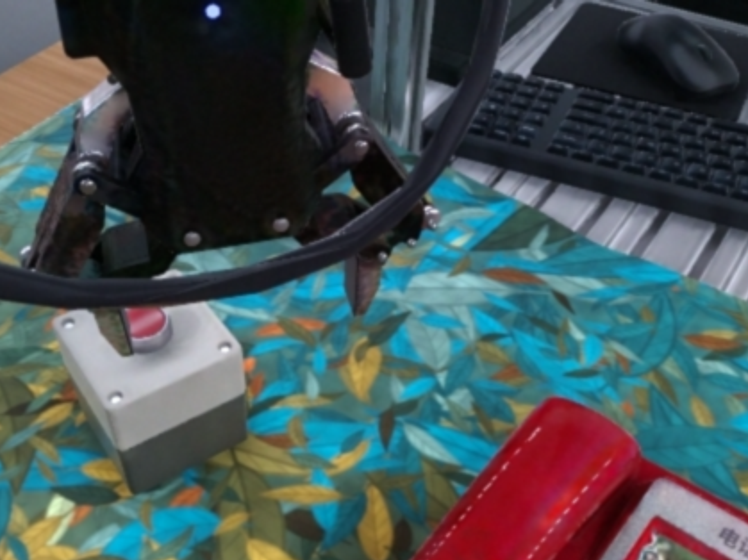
est. length of the black mouse at (x=679, y=66): 10.6cm.
the black mouse at (x=679, y=66) grip opening: 5.7cm.
proximity winner the red telephone handset at (x=548, y=444) vs the black mouse at (x=679, y=66): The red telephone handset.
distance camera to the black keyboard at (x=565, y=123): 67.5cm.
est. distance the black keyboard at (x=565, y=123) to the red telephone handset at (x=548, y=444): 37.9cm.
